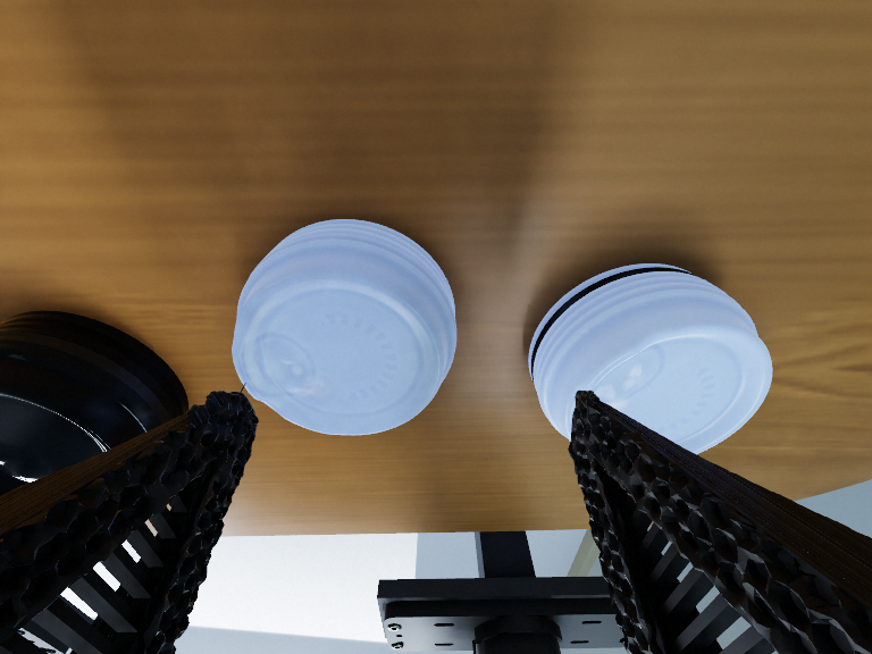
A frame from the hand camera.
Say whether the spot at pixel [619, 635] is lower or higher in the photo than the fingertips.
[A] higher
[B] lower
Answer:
B
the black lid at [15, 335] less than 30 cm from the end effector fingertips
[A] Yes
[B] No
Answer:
A
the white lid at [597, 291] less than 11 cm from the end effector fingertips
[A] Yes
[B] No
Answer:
A
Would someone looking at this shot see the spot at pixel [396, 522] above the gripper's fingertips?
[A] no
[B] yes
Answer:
A
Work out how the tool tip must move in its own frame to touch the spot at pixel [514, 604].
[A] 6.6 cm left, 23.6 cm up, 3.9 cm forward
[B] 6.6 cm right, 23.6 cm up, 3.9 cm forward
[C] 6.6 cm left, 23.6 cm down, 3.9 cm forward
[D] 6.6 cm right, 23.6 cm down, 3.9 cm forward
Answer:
D
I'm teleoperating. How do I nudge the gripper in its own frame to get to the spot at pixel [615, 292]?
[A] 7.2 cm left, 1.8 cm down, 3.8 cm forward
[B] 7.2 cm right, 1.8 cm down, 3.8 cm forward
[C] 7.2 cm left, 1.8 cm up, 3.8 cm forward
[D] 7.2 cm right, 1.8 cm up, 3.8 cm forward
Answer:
D
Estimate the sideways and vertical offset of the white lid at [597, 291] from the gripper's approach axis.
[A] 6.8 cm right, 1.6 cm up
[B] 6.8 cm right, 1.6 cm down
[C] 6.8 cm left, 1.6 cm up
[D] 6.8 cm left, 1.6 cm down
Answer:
A
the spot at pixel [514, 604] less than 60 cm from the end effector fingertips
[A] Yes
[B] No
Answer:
A
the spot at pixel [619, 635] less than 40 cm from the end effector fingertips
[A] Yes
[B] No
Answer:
A
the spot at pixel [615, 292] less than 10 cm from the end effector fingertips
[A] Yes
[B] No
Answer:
A
